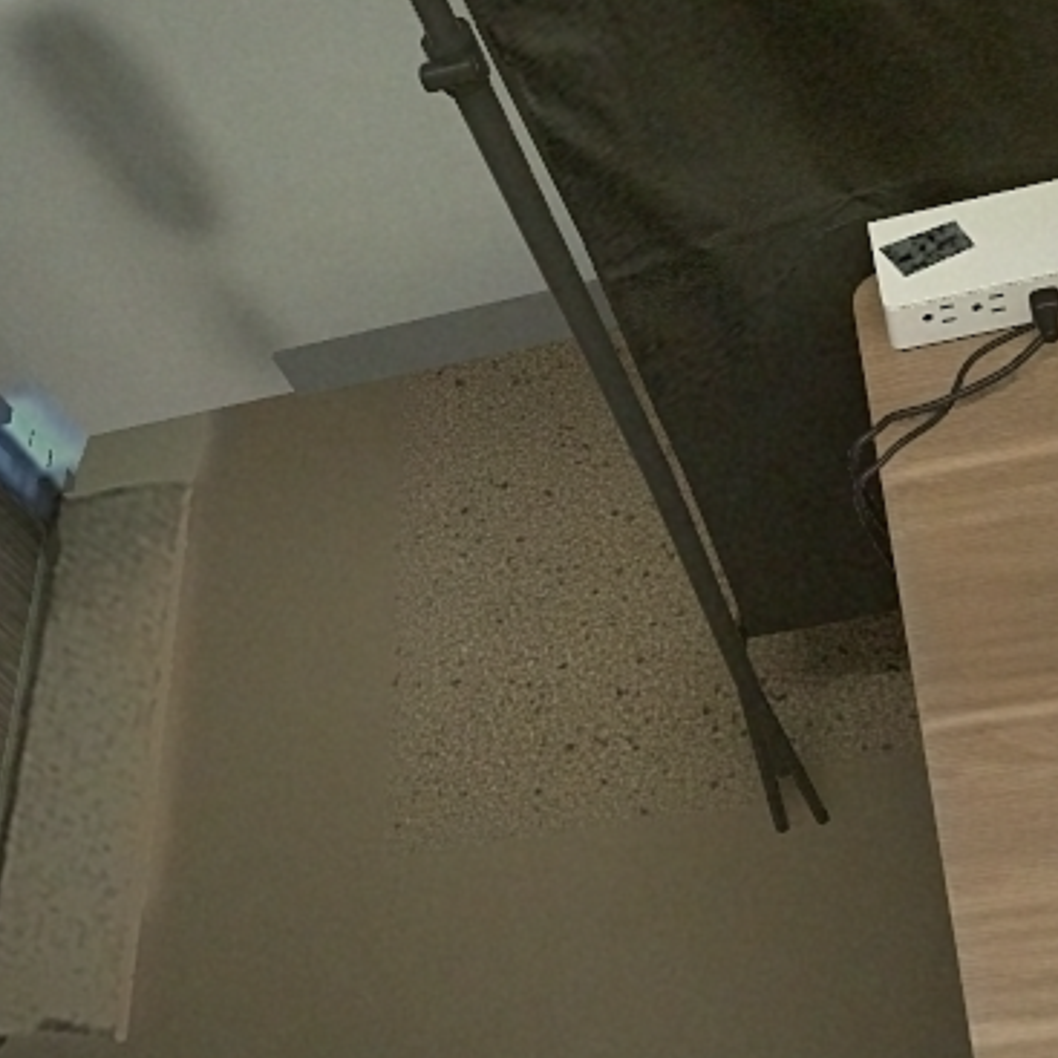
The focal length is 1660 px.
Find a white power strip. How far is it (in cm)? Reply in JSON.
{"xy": [958, 281], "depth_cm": 100.9}
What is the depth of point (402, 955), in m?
1.887
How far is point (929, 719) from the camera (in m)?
0.914
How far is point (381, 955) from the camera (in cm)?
189.5
